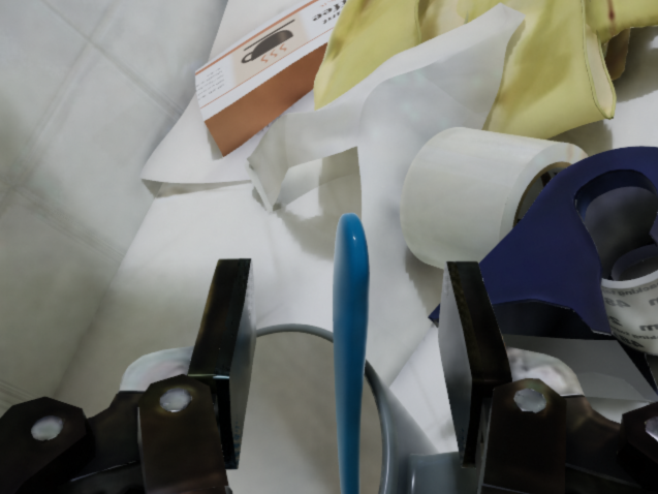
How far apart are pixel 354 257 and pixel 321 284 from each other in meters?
0.216

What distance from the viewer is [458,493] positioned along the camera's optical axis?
175mm

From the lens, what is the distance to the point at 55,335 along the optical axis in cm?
47.3

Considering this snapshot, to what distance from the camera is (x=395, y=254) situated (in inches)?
12.32

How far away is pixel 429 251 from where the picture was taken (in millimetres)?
295

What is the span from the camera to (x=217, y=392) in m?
0.127

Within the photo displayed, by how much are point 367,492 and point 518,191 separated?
0.122 metres

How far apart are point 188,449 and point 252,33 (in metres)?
0.453

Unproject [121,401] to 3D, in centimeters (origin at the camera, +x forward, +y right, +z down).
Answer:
(12.5, -3.4, 2.5)

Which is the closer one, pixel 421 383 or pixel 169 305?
pixel 421 383

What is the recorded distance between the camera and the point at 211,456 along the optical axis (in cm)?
10.8

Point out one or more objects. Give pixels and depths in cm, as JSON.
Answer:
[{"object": "blue knife", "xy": [348, 251], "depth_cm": 16.4}]

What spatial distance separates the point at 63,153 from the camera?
18.68 inches

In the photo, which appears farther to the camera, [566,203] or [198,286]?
[198,286]

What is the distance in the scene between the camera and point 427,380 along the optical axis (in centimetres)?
31.1

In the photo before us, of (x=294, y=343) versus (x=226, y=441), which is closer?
(x=226, y=441)

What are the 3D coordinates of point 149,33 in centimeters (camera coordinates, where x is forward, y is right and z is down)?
(51.9, -12.2, -14.5)

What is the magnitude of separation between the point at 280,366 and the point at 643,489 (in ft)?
0.469
